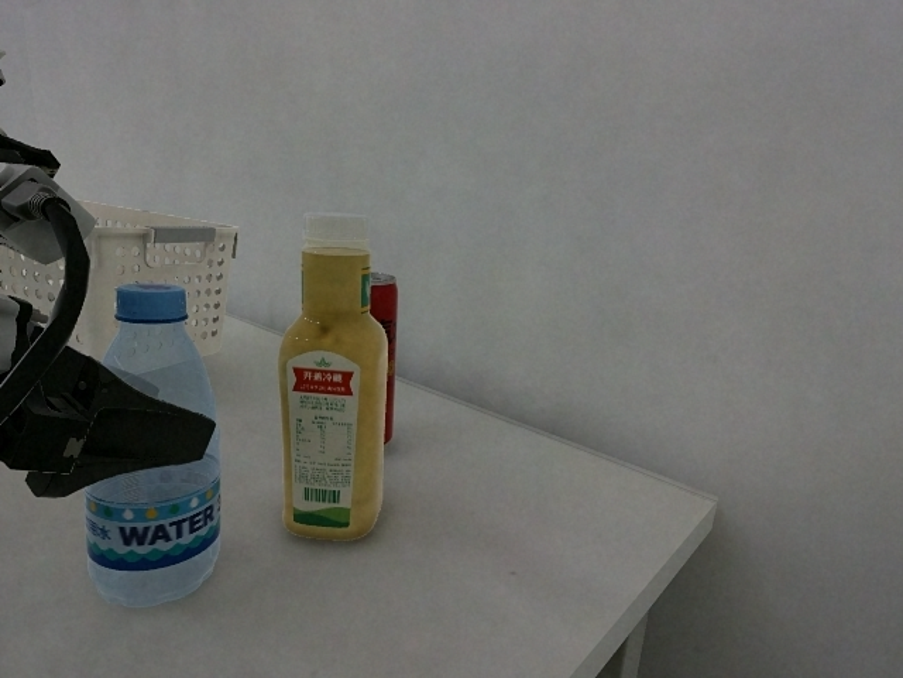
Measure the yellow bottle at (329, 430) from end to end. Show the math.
Real size ≈ 18.7 cm
Endpoints: (325, 539), (338, 240)
Size in the image = √((338 - 325)² + (539 - 240)²) = 299 px
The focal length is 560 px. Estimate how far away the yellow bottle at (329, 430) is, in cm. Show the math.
Distance from the camera = focal length · real size / size in the image = 560 · 18.7 / 299 = 35.0 cm
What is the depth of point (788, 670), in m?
0.425
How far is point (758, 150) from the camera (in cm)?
38.3
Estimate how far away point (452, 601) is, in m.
0.316
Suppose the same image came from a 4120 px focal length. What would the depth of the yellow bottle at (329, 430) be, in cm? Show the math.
Distance from the camera = focal length · real size / size in the image = 4120 · 18.7 / 299 = 257.7 cm
